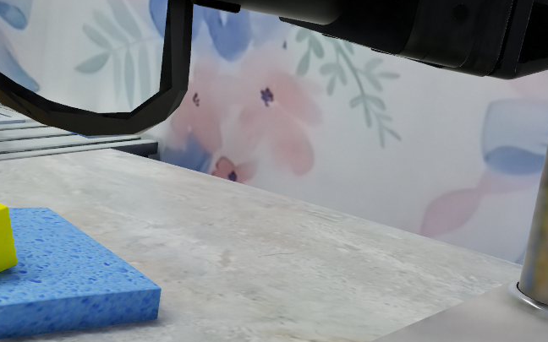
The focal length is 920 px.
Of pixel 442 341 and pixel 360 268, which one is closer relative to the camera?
pixel 442 341

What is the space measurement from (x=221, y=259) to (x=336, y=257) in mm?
69

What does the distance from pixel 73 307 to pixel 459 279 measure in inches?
8.96

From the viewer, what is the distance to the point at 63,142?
2.280 feet

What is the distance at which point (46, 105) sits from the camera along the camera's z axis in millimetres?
219

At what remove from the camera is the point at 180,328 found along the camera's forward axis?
37.1 centimetres

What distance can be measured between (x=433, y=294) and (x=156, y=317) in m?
0.155

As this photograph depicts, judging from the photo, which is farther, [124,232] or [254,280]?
[124,232]

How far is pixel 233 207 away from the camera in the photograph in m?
0.572

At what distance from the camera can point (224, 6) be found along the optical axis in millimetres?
203

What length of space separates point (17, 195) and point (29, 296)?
0.196m

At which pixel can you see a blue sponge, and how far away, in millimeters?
(73, 266), 381 millimeters

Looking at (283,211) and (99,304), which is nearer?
(99,304)

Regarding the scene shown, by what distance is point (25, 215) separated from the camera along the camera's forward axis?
44.2 cm

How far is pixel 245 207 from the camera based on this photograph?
576 mm

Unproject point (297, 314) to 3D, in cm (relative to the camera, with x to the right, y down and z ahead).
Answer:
(1.0, 6.4, 40.7)

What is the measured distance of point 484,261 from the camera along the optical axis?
537 mm

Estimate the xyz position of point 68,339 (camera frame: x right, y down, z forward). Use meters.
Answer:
(-0.077, 0.063, 0.344)
